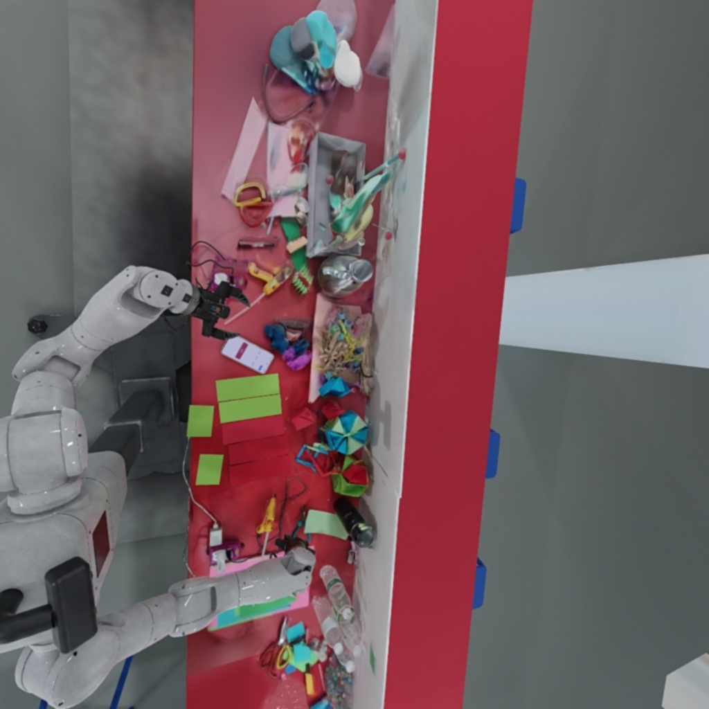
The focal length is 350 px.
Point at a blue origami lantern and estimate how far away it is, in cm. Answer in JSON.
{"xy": [347, 425], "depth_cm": 128.8}
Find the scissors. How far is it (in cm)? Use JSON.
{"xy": [257, 202], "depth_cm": 115.5}
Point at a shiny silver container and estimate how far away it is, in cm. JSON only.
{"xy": [346, 264], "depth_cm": 110.9}
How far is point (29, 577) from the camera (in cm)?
54.5
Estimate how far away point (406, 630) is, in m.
1.622
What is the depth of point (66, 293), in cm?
159.5
